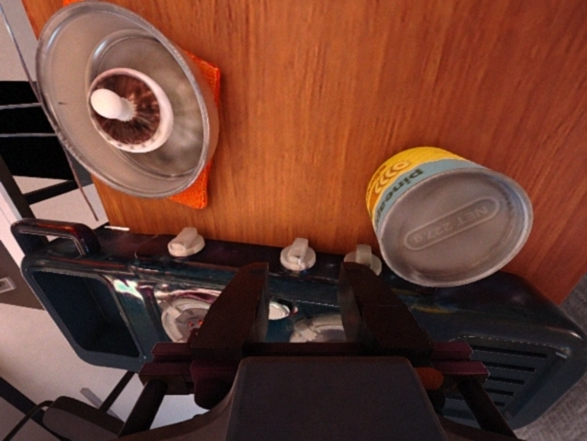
The estimated depth of the spot at pixel (x=494, y=203) from the camera is 4.3 inches.
The spot at pixel (x=78, y=277) appears at a camera distance of 9.2 inches.
From the camera's viewpoint, the farther of the spot at pixel (x=239, y=344) and the spot at pixel (x=184, y=90) is the spot at pixel (x=184, y=90).
The camera depth at the spot at pixel (x=97, y=107) is 4.4 inches.
